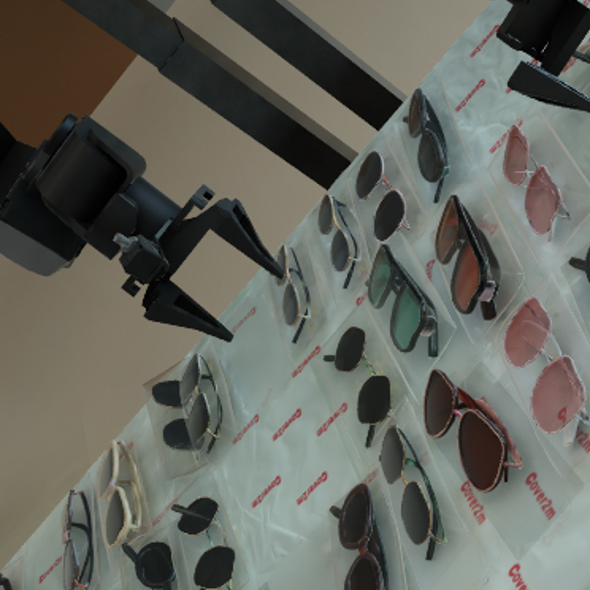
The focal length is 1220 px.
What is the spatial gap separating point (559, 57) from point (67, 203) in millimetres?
417

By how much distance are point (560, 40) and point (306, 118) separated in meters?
0.648

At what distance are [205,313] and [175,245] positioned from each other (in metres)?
0.084

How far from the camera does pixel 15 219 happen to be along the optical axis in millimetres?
1201

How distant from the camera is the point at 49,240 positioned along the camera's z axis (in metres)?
1.211

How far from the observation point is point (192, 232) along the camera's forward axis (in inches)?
40.04

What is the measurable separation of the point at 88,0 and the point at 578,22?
61.5 cm

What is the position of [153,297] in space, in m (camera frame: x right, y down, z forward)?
(-0.120, 0.002, 1.053)

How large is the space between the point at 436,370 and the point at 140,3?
60.2 centimetres

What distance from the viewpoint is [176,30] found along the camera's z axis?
4.465ft

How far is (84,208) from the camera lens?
1.028 m

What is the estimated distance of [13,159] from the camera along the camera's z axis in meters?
1.317

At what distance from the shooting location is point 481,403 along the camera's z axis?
0.930 m

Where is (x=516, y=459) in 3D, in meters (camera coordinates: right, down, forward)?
(0.159, 0.118, 0.859)

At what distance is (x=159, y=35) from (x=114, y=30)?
4.7 cm

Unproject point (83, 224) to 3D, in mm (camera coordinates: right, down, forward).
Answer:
(-175, -58, 1033)

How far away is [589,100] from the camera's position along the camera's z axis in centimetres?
81.8

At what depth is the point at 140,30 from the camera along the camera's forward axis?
1.323 metres
